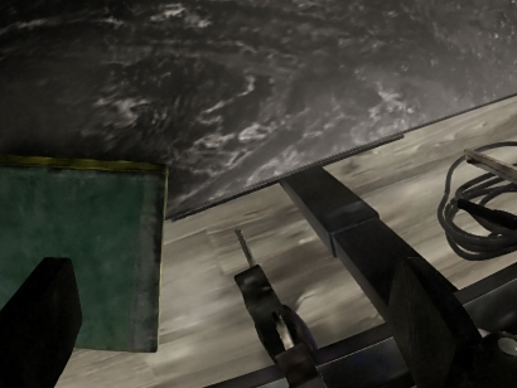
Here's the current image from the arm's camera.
[request] Looking down the gripper's axis, how far ahead of the tips is the spot at pixel [251, 286]?
[reply] 15.8 centimeters
[request] Please state the horizontal and vertical adjustment that aligns the gripper's axis with the spot at pixel [251, 286].
[reply] 1.2 centimeters to the right and 10.3 centimeters down
[request] Left or right: where is the spot at pixel [129, 348] relative to the jaws?
[reply] left
[request] How far forward of the tool tip is the spot at pixel [129, 348], along the tool axis?
[reply] 3.0 centimeters
[request] Relative to the claw's center line in the wrist camera, how far up or down is the spot at pixel [129, 348]?
[reply] 5.6 centimeters down
